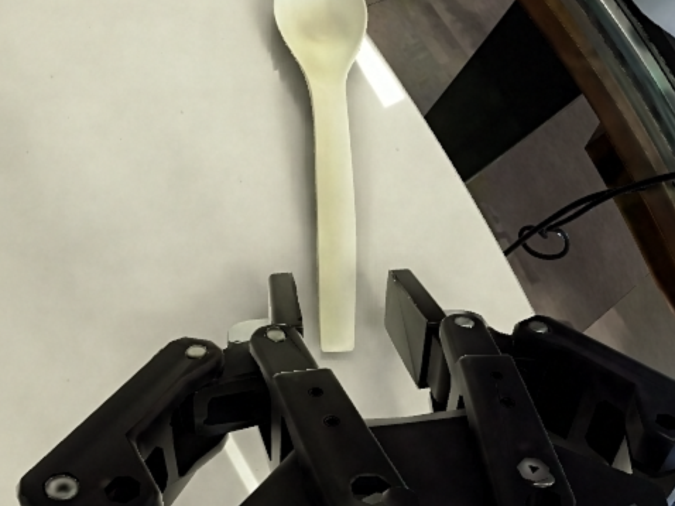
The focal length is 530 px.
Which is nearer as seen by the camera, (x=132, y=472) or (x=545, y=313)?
(x=132, y=472)

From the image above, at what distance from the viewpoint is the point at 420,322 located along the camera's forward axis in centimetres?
14.0

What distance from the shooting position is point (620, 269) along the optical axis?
1.199 m

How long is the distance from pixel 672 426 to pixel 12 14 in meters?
0.256

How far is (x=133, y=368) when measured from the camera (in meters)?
0.164

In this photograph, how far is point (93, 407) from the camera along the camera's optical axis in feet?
0.523

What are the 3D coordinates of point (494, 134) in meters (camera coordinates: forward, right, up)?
(0.598, 0.187, 0.135)

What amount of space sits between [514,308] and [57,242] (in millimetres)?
167

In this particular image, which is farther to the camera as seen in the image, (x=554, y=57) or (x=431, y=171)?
(x=554, y=57)

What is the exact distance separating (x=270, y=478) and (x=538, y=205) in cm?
120.6

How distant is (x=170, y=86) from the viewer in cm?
18.3

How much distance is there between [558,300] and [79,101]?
3.797ft

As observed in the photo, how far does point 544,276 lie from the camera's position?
1.153 m

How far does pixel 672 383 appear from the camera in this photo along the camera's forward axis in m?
0.100

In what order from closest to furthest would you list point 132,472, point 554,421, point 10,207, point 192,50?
point 132,472 < point 554,421 < point 10,207 < point 192,50

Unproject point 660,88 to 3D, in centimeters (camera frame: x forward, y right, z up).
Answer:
(33.7, 24.5, 11.5)

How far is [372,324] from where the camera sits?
0.597ft
